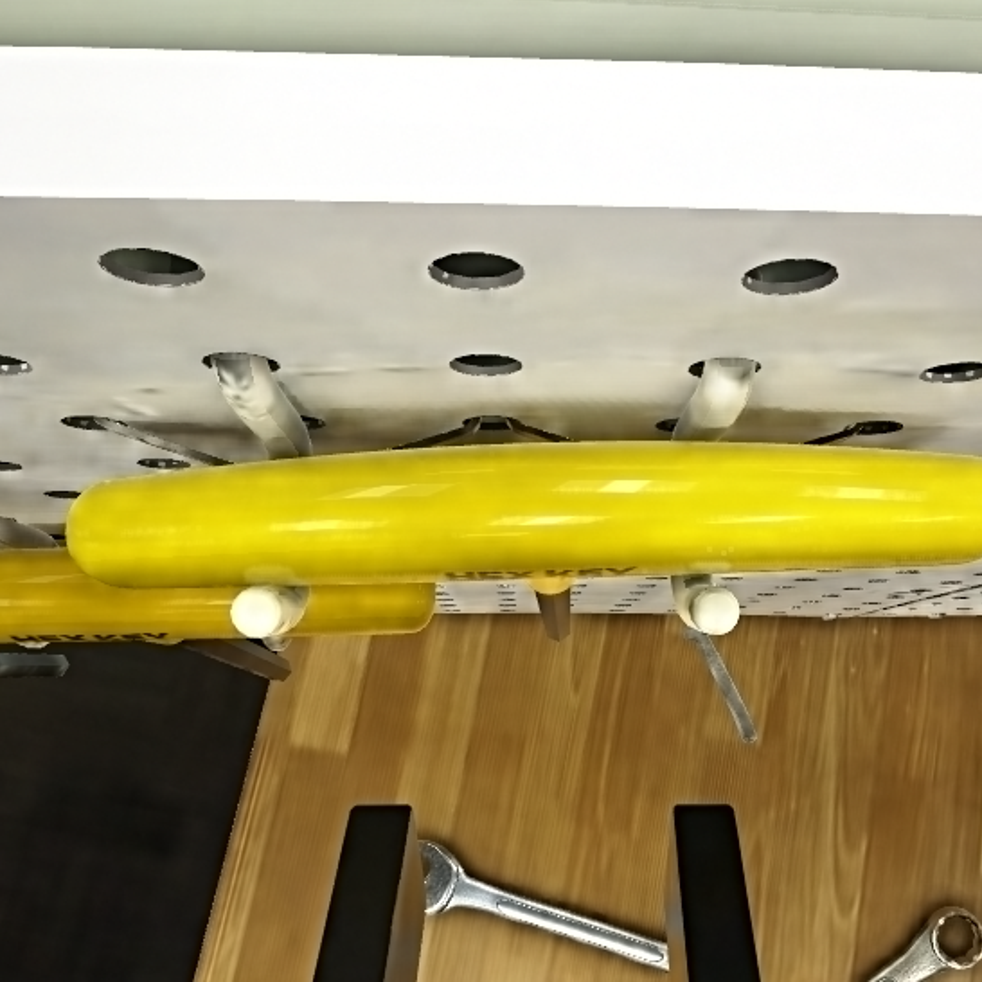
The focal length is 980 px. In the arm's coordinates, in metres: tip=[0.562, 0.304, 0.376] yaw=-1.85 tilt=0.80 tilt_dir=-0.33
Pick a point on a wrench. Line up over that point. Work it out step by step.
Wrench: at (457, 883)
Going straight down, the gripper lands at: (522, 718)
Gap right in the picture ~ -0.028 m
Gap up in the picture ~ -0.070 m
Picture right, in the arm's axes = (cos(yaw), sin(yaw)) = (cos(-1.85), sin(-1.85)) = (-0.276, -0.961)
Picture up, in the arm's axes = (-sin(yaw), cos(yaw)) = (0.961, -0.276)
Move = gap right * picture right + gap up * picture up = -0.028 * (-0.276, -0.961) + (-0.070) * (0.961, -0.276) = (-0.060, 0.046) m
Target = tip + move = (0.562, 0.304) + (-0.060, 0.046) = (0.502, 0.350) m
Distance to move = sqrt((-0.060)**2 + 0.046**2) = 0.076 m
Lined up before moving (within 0.02 m)? 0.076 >= 0.02, so no
